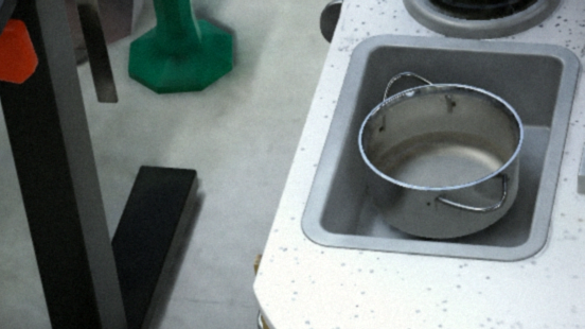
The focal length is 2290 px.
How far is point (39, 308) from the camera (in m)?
2.508
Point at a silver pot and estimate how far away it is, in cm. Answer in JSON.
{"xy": [455, 174], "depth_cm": 185.1}
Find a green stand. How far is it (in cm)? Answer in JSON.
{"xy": [158, 61], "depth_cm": 277.2}
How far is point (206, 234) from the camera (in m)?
2.570
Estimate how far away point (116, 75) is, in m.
2.798
